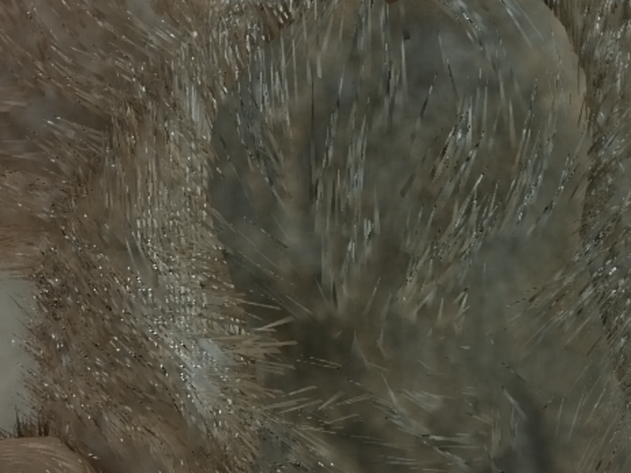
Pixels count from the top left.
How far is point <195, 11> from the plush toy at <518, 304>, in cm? 12.3cm
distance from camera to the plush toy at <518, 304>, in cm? 9.7cm
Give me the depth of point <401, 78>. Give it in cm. 9.0cm
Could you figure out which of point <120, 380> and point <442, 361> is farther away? Point <120, 380>
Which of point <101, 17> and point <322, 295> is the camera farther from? Point <101, 17>
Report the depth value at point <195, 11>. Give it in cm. 20.8cm
